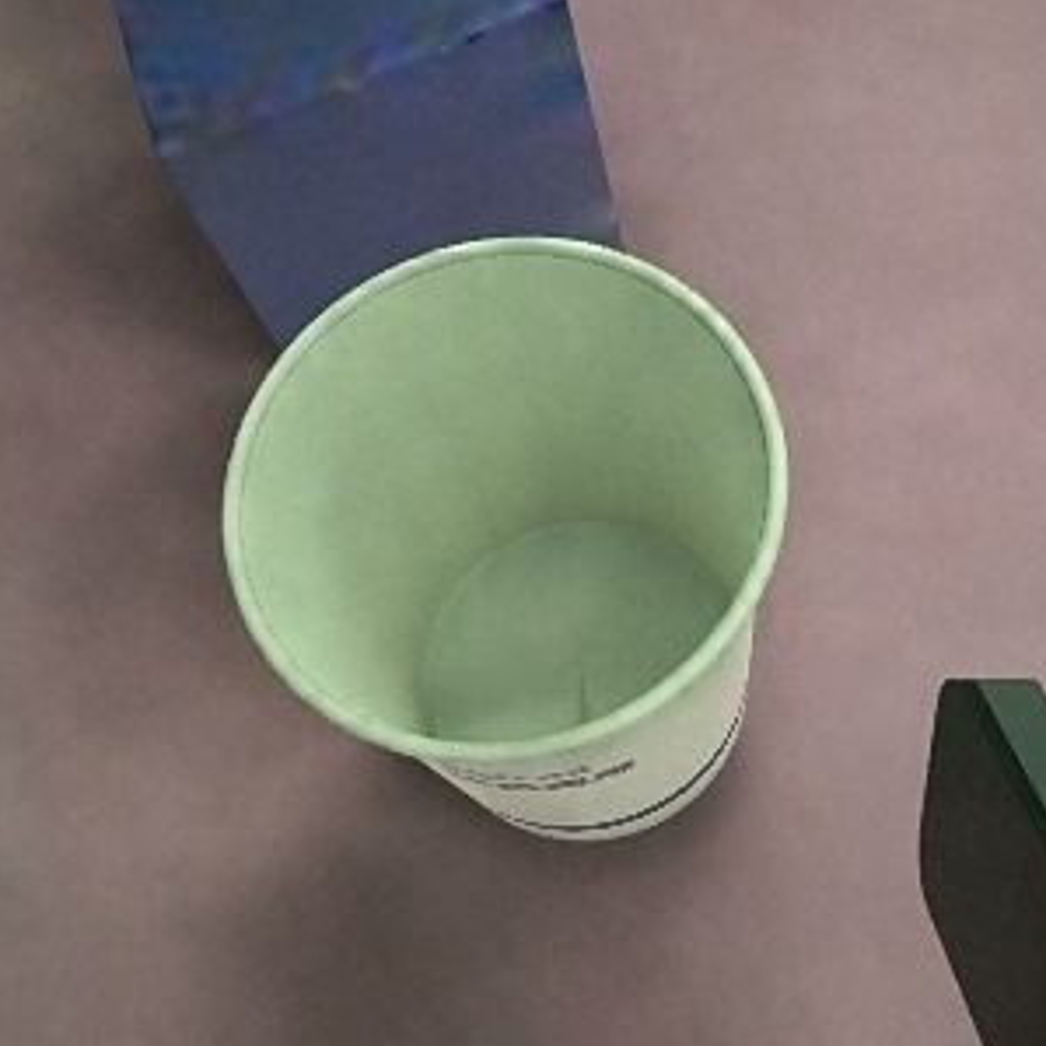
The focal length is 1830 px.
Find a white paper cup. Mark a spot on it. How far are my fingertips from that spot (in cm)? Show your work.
Where the fingertips would meet: at (424, 732), depth ≈ 16.0 cm
White paper cup: at (557, 526), depth ≈ 31.6 cm
Forward = object depth − fingertip depth = 31.6 − 16.0 = 15.6 cm
Right of the fingertips ≈ 2.4 cm
Down from the fingertips ≈ -1.3 cm
Total distance = √(forward² + right² + down²) = √(15.6² + 2.4² + (-1.3)²) = 15.8 cm
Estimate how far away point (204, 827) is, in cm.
31.7
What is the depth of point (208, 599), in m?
0.34
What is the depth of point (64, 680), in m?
0.34
